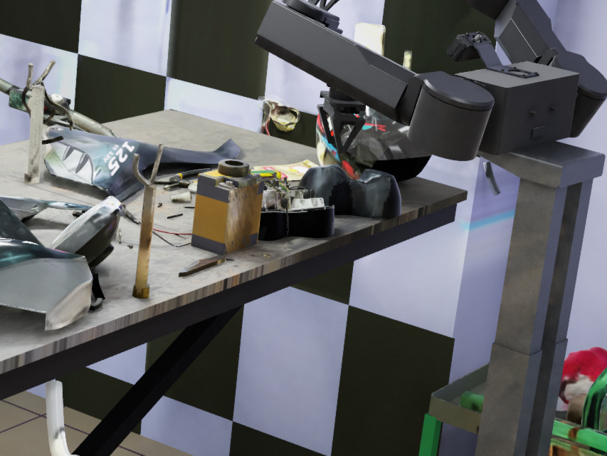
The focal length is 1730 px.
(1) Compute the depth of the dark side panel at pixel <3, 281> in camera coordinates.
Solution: 2.58 metres
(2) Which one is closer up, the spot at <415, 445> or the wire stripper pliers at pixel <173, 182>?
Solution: the wire stripper pliers at pixel <173, 182>
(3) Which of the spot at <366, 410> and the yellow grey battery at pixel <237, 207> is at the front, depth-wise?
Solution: the yellow grey battery at pixel <237, 207>
